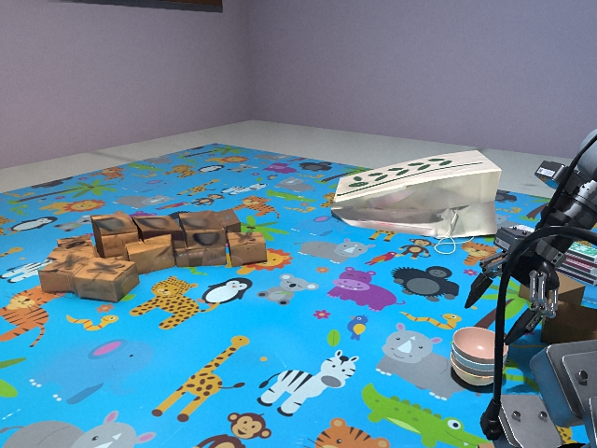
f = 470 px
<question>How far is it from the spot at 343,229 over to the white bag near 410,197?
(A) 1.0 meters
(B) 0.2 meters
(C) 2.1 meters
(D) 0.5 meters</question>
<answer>B</answer>
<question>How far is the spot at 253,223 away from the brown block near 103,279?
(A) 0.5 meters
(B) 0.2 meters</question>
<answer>A</answer>
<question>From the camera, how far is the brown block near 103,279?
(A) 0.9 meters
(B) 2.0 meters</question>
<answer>A</answer>
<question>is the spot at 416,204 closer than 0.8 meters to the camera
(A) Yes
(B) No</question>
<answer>B</answer>
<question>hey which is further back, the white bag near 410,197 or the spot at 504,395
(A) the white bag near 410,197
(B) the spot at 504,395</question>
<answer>A</answer>
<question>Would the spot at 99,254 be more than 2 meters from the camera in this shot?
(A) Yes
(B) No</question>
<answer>B</answer>
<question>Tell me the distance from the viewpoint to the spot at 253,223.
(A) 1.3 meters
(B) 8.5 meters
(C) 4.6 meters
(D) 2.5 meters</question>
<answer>A</answer>
